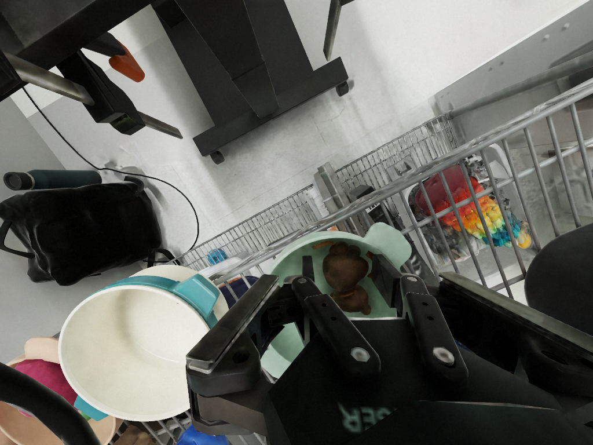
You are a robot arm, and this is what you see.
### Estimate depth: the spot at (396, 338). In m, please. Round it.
approximately 0.08 m

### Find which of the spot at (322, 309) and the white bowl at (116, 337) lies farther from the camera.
the white bowl at (116, 337)

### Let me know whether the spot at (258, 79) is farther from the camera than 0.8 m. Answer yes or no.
no

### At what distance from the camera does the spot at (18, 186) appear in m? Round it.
approximately 0.67 m

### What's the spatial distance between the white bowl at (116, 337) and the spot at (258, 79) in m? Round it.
approximately 0.55 m

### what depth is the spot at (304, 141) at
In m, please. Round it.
approximately 0.88 m

